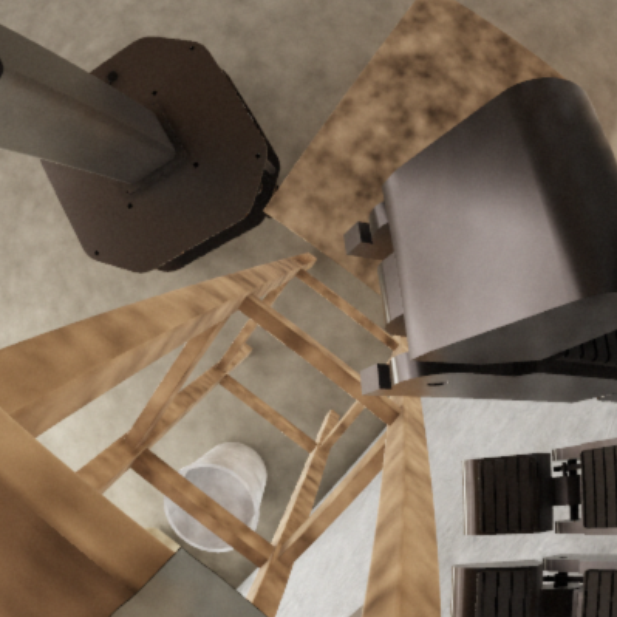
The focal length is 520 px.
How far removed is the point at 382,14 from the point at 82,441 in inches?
69.81

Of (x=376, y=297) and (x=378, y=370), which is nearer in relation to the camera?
(x=378, y=370)

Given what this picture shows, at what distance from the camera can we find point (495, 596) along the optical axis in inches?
4.51

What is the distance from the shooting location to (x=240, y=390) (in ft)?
3.871

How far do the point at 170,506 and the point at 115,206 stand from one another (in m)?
0.861

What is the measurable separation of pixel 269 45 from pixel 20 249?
110.5cm

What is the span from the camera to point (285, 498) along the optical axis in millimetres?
1625

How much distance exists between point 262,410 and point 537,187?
116.5 cm

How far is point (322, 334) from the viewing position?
157.3cm

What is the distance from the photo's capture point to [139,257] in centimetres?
119.2

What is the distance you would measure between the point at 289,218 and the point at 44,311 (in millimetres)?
1039

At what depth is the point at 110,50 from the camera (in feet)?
5.156

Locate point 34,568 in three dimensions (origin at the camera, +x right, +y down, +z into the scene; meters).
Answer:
(-0.080, 0.075, 0.124)

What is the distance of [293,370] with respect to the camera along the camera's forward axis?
1.591m

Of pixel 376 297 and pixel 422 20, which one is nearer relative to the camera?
pixel 422 20

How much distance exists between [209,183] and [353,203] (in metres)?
0.324

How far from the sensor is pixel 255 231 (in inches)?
61.87

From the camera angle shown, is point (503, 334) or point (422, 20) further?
point (422, 20)

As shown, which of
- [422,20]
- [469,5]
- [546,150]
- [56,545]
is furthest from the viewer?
[469,5]

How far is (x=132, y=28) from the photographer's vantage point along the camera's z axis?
1.558 metres

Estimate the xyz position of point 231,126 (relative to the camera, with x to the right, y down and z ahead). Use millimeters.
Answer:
(-160, -423, 1146)

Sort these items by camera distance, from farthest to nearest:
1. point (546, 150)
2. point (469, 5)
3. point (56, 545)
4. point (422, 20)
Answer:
point (469, 5)
point (422, 20)
point (56, 545)
point (546, 150)

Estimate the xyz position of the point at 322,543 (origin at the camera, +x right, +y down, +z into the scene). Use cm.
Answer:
(5.0, 59.2, 123.5)
